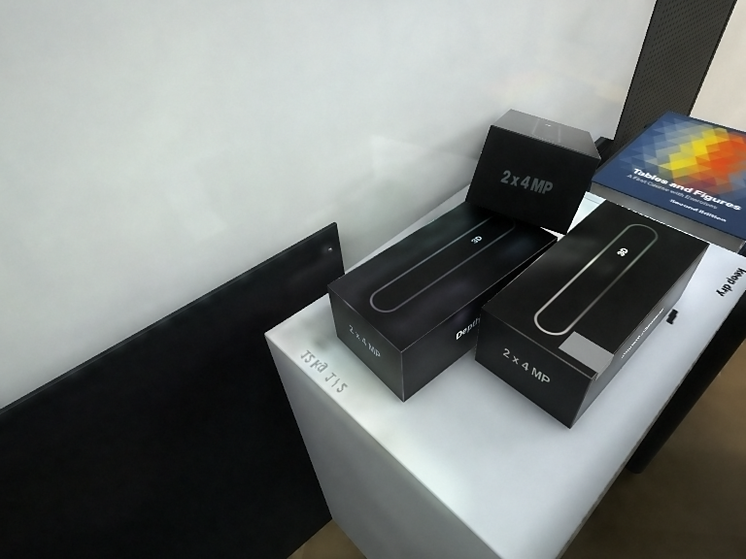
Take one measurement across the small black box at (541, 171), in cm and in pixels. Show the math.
Real size ≈ 10.0 cm
Edges: (481, 151), (587, 187)
Size in the image = √((587 − 481)² + (187 − 151)²) = 112 px
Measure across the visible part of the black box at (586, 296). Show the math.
Real size ≈ 11.6 cm
Edges: (539, 257), (641, 343)
Size in the image = √((641 − 539)² + (343 − 257)²) = 133 px
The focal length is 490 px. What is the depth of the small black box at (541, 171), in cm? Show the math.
Depth = focal length × real size ÷ size in the image = 490 × 10.0 ÷ 112 = 43.8 cm
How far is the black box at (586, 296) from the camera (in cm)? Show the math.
Depth = focal length × real size ÷ size in the image = 490 × 11.6 ÷ 133 = 42.7 cm
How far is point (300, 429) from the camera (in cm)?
64.4
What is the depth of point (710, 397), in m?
1.006
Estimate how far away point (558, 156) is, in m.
0.439
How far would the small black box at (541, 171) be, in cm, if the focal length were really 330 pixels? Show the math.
Depth = focal length × real size ÷ size in the image = 330 × 10.0 ÷ 112 = 29.5 cm
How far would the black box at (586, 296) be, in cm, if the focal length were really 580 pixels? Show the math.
Depth = focal length × real size ÷ size in the image = 580 × 11.6 ÷ 133 = 50.6 cm
